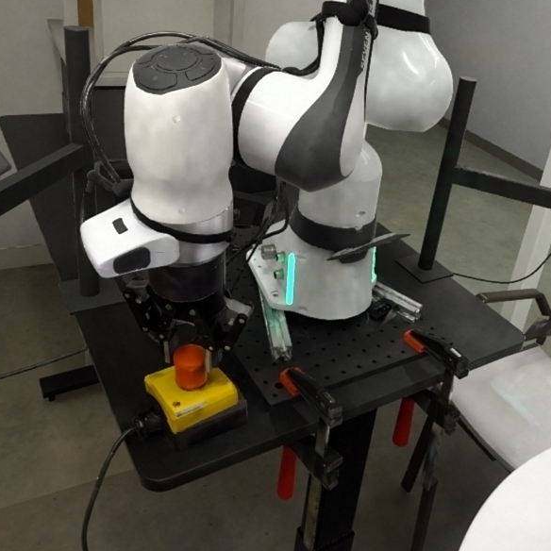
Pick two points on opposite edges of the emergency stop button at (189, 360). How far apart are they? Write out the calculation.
Actual size ≈ 4.7 cm
Edges: (189, 344), (191, 388)
Apparent size = √((191 − 189)² + (388 − 344)²) = 44 px
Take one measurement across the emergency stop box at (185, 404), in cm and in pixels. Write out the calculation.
Actual size ≈ 11.5 cm
Edges: (134, 425), (235, 384)
Apparent size = √((235 − 134)² + (425 − 384)²) = 109 px
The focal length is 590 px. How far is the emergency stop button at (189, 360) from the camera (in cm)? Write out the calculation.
Distance from the camera = focal length × actual size / apparent size = 590 × 4.7 / 44 = 63.0 cm
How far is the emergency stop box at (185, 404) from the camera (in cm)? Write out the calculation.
Distance from the camera = focal length × actual size / apparent size = 590 × 11.5 / 109 = 62.2 cm
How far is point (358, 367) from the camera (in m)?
0.81
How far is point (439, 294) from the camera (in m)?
1.01
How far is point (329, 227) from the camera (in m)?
0.80
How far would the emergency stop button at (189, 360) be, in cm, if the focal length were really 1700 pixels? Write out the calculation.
Distance from the camera = focal length × actual size / apparent size = 1700 × 4.7 / 44 = 181.6 cm
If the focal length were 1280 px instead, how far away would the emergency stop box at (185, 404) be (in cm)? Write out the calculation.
Distance from the camera = focal length × actual size / apparent size = 1280 × 11.5 / 109 = 135.0 cm
